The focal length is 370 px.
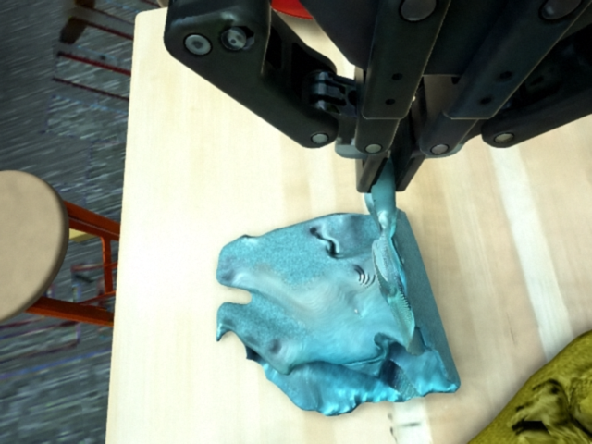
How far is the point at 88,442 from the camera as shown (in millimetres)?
1257

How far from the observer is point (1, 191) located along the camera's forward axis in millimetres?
803

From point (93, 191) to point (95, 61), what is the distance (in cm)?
65.7

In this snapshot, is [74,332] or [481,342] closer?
[481,342]

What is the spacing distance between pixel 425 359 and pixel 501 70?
0.28 metres

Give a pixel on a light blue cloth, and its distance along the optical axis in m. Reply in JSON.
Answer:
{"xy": [318, 275], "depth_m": 0.345}

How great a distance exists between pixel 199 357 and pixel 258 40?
331mm

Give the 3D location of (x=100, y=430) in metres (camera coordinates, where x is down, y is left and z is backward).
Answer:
(0.707, 0.663, -1.263)

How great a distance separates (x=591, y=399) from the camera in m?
0.29

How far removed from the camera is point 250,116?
16.69 inches

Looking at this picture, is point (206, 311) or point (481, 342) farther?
point (206, 311)

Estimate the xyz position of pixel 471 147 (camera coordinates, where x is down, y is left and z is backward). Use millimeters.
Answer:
(-76, -178, -378)

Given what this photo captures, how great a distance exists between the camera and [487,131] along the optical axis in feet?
0.37

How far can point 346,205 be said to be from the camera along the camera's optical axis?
377 millimetres

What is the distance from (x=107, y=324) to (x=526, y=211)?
1015 millimetres

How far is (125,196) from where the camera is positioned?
41.4cm

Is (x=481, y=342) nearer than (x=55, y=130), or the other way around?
(x=481, y=342)

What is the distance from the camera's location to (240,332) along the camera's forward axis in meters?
0.35
